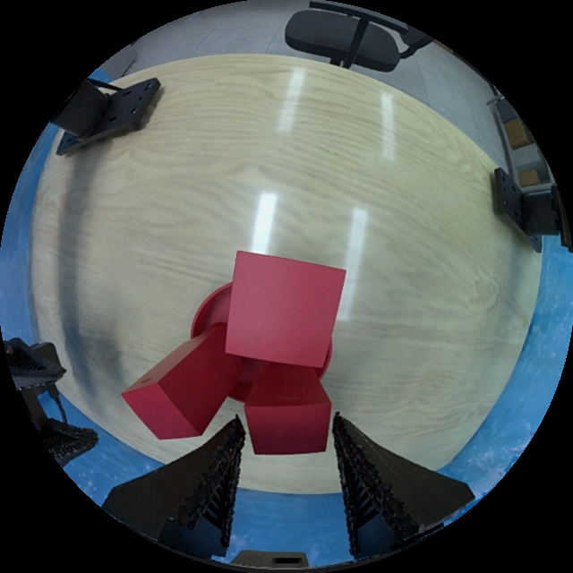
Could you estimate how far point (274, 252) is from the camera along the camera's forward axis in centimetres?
14.9

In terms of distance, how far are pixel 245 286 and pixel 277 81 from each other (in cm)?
21.3

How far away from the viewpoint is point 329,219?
146 mm

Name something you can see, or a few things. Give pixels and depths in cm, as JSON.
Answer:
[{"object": "red leg", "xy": [286, 401], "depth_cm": 7.2}]

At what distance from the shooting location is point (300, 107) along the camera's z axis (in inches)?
5.08

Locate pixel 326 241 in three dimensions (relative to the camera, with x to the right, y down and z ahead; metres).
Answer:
(0.031, -0.035, 0.149)

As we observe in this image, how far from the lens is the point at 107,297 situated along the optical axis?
0.496 feet

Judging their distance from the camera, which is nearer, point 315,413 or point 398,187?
point 315,413

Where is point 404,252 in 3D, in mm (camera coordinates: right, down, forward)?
(103, -29, 151)

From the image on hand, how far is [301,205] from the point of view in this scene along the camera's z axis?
0.144m

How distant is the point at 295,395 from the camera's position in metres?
0.078

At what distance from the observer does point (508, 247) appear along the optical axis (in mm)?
152

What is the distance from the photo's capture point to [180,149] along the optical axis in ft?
0.434

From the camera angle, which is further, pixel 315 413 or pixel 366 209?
pixel 366 209

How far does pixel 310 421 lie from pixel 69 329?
0.330 m

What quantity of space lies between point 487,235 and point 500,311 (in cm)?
11.8

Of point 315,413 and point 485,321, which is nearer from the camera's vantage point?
point 315,413

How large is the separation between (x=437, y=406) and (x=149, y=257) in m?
0.382
